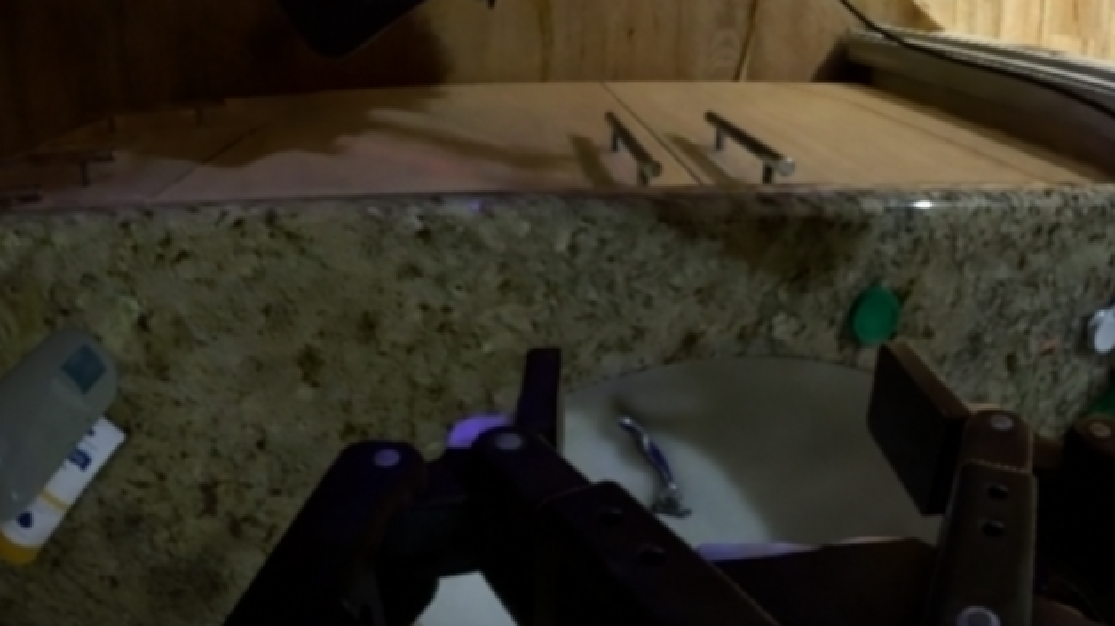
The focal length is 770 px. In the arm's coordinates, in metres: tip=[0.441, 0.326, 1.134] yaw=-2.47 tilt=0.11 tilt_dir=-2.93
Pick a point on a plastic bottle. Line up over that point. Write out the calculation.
Plastic bottle: pixel (13, 442)
Spot straight below the gripper: (532, 40)
Error right in the image ~ -0.291 m
Error up in the image ~ -0.107 m
Image right, in the arm's axes = (cos(yaw), sin(yaw)) = (cos(-2.47), sin(-2.47)) = (-0.783, -0.622)
Image up, in the arm's axes = (-sin(yaw), cos(yaw)) = (0.622, -0.783)
Move = error right * image right + error up * image up = -0.291 * (-0.783, -0.622) + (-0.107) * (0.622, -0.783) = (0.161, 0.265) m
Target = tip + move = (0.441, 0.326) + (0.161, 0.265) = (0.602, 0.591) m
Length of the move = sqrt(0.161**2 + 0.265**2) = 0.310 m
Lined up before moving (within 0.02 m)? 0.310 >= 0.02, so no
